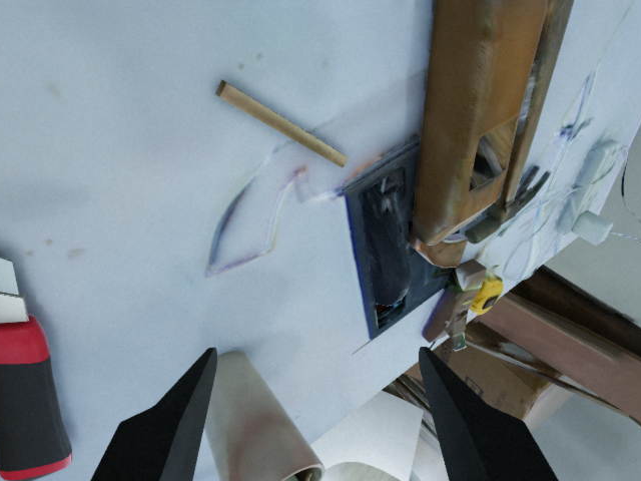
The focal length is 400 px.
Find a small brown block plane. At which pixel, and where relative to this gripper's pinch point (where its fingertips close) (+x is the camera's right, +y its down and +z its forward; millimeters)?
(467, 278), offset (183, 13, 384)

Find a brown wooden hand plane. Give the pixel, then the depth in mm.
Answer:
(488, 70), 255 mm

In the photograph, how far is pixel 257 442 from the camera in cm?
28.7

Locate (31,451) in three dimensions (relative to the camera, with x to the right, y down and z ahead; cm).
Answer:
(-19.0, 13.9, 25.7)

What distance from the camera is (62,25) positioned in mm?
164

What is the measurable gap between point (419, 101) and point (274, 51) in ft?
0.443

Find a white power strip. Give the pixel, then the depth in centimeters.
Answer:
[609, 153], 54.8 centimeters

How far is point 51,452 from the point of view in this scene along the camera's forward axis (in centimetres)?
26.8

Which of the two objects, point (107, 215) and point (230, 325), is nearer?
point (107, 215)

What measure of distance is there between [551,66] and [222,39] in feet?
0.945

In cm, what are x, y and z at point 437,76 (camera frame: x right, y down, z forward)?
(8.2, -11.6, 28.5)

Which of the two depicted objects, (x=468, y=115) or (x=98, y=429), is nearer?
(x=468, y=115)

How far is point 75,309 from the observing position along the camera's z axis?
0.242m

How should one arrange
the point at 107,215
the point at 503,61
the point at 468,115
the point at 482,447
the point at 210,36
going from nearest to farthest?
the point at 482,447 < the point at 210,36 < the point at 107,215 < the point at 503,61 < the point at 468,115

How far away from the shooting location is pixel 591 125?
513 millimetres

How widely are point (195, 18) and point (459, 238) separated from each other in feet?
1.174

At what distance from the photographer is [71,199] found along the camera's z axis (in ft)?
0.673

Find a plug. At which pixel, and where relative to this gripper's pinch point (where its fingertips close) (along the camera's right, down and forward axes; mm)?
(585, 221), offset (396, -62, 490)

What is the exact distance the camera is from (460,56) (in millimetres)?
262

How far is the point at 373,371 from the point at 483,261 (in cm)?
21.7

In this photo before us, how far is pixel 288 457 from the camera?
0.923 feet
